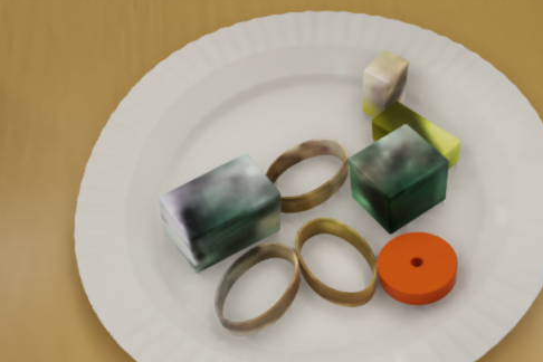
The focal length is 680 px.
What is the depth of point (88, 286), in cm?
29.2
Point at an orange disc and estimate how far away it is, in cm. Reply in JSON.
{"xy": [419, 260], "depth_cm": 29.6}
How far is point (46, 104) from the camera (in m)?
0.372
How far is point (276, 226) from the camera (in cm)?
31.3
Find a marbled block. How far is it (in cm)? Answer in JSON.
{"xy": [213, 219], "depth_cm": 28.8}
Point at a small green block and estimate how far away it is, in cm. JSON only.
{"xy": [408, 161], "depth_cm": 30.0}
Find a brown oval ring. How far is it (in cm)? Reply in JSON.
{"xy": [243, 260], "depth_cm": 30.0}
